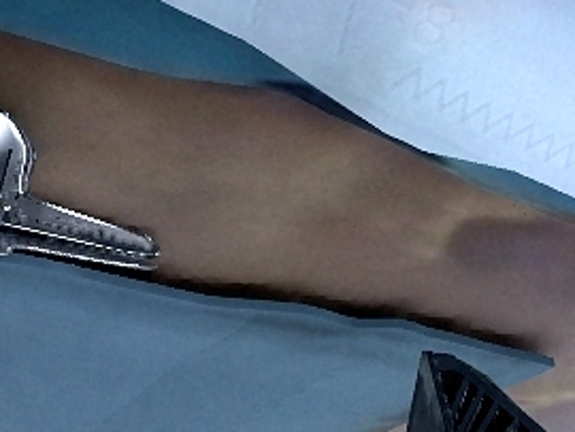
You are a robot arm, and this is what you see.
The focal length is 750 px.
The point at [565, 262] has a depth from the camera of 27.2 centimetres.
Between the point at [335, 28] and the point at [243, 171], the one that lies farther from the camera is the point at [243, 171].
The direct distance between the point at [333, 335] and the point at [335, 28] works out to 16.7 centimetres.
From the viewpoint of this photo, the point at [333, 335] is 29.8 centimetres away.
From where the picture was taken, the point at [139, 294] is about 26.9 centimetres away.
